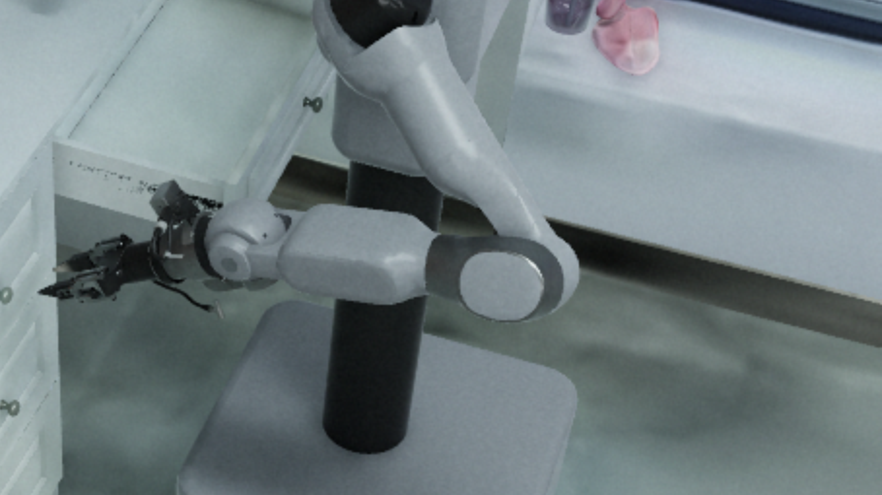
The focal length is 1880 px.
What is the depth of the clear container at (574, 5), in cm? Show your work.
Physical size: about 8.1 cm
Edge pixels: (546, 1), (592, 8)
Size in the image = sqrt((592 - 546)^2 + (8 - 1)^2) = 47 px
Distance = focal length * physical size / size in the image = 1880 * 8.1 / 47 = 324.0 cm
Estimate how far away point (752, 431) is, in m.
3.25
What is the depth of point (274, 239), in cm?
221.9
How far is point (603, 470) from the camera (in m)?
3.16
